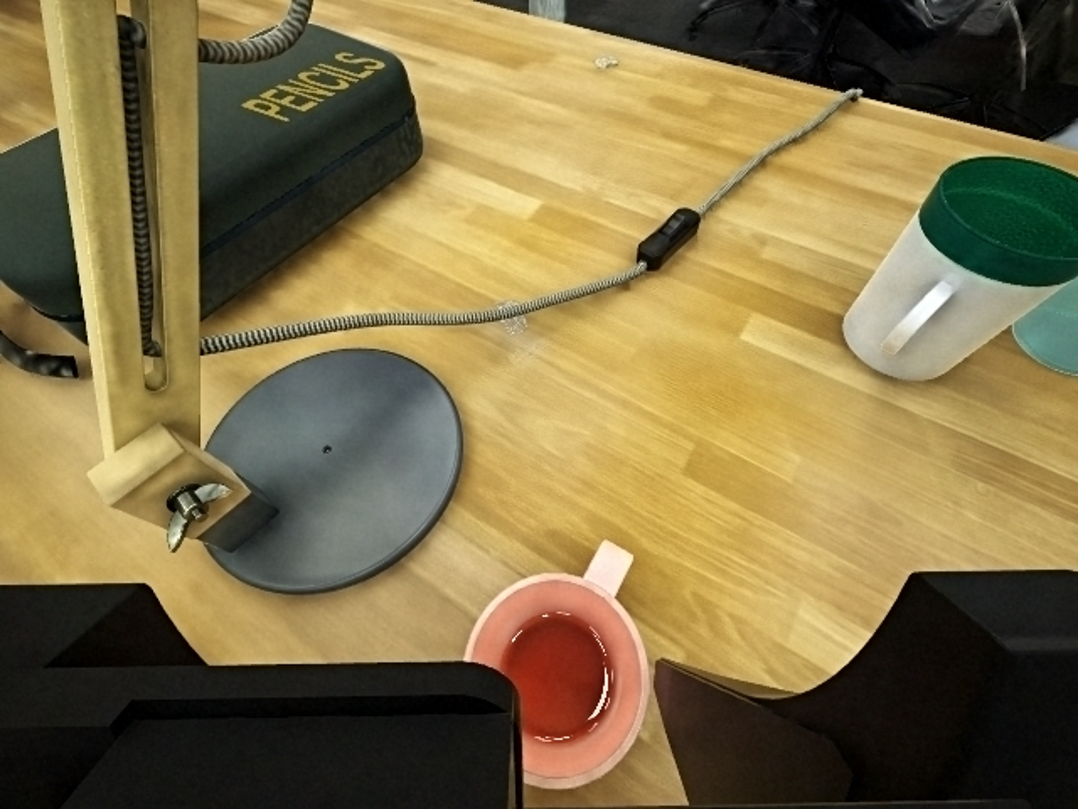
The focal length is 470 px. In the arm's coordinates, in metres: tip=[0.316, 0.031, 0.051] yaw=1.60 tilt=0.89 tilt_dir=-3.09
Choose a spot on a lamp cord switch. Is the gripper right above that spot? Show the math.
Lamp cord switch: pixel (672, 230)
Going straight down, the gripper lands at: (542, 676)
Error right in the image ≈ 0.098 m
Error up in the image ≈ 0.273 m
Image right, in the arm's axes = (cos(yaw), sin(yaw)) = (cos(1.60), sin(1.60)) = (-0.029, 1.000)
Image up, in the arm's axes = (-sin(yaw), cos(yaw)) = (-1.000, -0.029)
Move = error right * image right + error up * image up = 0.098 * (-0.029, 1.000) + 0.273 * (-1.000, -0.029) = (-0.276, 0.090) m
New position = tip + move = (0.316, 0.031) + (-0.276, 0.090) = (0.040, 0.121) m
Length of the move = sqrt((-0.276)^2 + 0.090^2) = 0.290 m
Lined up (within 0.02 m)? 0.290 >= 0.02, so no
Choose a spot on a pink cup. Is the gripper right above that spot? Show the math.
Pink cup: pixel (576, 730)
Going straight down, the gripper lands at: (542, 676)
Error right in the image ≈ 0.013 m
Error up in the image ≈ -0.018 m
Image right, in the arm's axes = (cos(yaw), sin(yaw)) = (cos(1.60), sin(1.60)) = (-0.029, 1.000)
Image up, in the arm's axes = (-sin(yaw), cos(yaw)) = (-1.000, -0.029)
Move = error right * image right + error up * image up = 0.013 * (-0.029, 1.000) + (-0.018) * (-1.000, -0.029) = (0.018, 0.014) m
New position = tip + move = (0.316, 0.031) + (0.018, 0.014) = (0.334, 0.045) m
Length of the move = sqrt(0.018^2 + 0.014^2) = 0.023 m
Lined up (within 0.02 m)? 0.023 >= 0.02, so no
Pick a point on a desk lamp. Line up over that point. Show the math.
Desk lamp: pixel (282, 521)
Going straight down, the gripper lands at: (542, 676)
Error right in the image ≈ -0.134 m
Error up in the image ≈ 0.072 m
Image right, in the arm's axes = (cos(yaw), sin(yaw)) = (cos(1.60), sin(1.60)) = (-0.029, 1.000)
Image up, in the arm's axes = (-sin(yaw), cos(yaw)) = (-1.000, -0.029)
Move = error right * image right + error up * image up = -0.134 * (-0.029, 1.000) + 0.072 * (-1.000, -0.029) = (-0.068, -0.136) m
New position = tip + move = (0.316, 0.031) + (-0.068, -0.136) = (0.248, -0.105) m
Length of the move = sqrt((-0.068)^2 + (-0.136)^2) = 0.152 m
Lined up to begin with (within 0.02 m)? 0.152 >= 0.02, so no
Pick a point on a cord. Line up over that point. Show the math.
Cord: pixel (509, 309)
Going straight down, the gripper lands at: (542, 676)
Error right in the image ≈ -0.016 m
Error up in the image ≈ 0.198 m
Image right, in the arm's axes = (cos(yaw), sin(yaw)) = (cos(1.60), sin(1.60)) = (-0.029, 1.000)
Image up, in the arm's axes = (-sin(yaw), cos(yaw)) = (-1.000, -0.029)
Move = error right * image right + error up * image up = -0.016 * (-0.029, 1.000) + 0.198 * (-1.000, -0.029) = (-0.198, -0.022) m
New position = tip + move = (0.316, 0.031) + (-0.198, -0.022) = (0.118, 0.009) m
Length of the move = sqrt((-0.198)^2 + (-0.022)^2) = 0.199 m
Lined up to begin with (within 0.02 m)? 0.199 >= 0.02, so no
